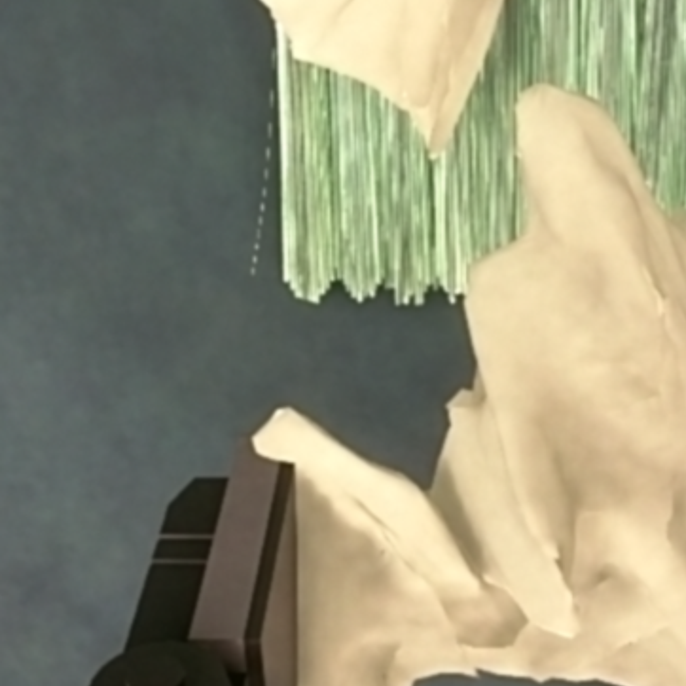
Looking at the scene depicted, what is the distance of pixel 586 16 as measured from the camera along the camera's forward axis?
20.1cm

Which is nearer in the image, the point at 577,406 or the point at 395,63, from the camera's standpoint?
the point at 577,406

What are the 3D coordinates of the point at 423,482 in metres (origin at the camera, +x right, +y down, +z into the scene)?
(0.013, 0.022, 0.245)

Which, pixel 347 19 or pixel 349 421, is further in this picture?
pixel 349 421

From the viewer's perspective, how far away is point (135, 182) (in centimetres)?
22.2

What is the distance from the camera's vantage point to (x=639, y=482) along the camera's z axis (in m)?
0.157

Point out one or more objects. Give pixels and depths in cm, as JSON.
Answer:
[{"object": "white paper scrap", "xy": [565, 563], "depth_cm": 15.2}]

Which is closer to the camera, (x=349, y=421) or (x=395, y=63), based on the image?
(x=395, y=63)

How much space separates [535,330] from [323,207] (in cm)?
7.0

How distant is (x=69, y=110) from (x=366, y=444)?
6.8cm

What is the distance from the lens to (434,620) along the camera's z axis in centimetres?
16.6

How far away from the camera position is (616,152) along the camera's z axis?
14.6 cm

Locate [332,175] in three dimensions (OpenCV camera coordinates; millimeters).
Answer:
(-1, -23, 214)

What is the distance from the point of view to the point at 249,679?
14.2 cm

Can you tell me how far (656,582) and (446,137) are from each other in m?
0.060

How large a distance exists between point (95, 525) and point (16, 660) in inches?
1.36

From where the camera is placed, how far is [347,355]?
0.768 feet

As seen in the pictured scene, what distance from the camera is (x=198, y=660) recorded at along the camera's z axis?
5.34 inches
